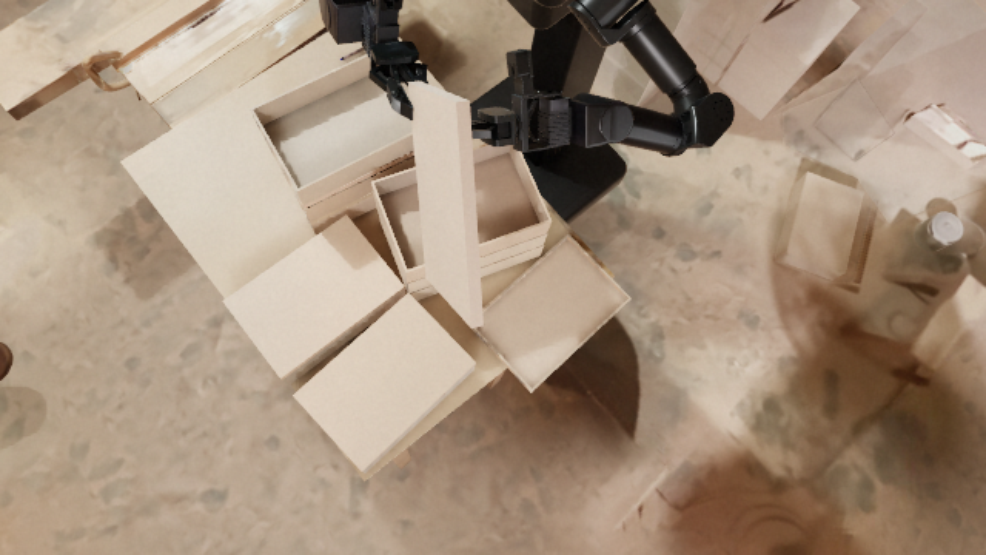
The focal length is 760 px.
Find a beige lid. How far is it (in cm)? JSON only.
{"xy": [450, 116], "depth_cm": 108.8}
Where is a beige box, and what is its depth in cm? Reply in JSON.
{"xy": [492, 258], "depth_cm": 181.6}
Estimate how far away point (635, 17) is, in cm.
145.1
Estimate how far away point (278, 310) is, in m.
1.763
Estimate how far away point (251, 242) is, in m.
1.912
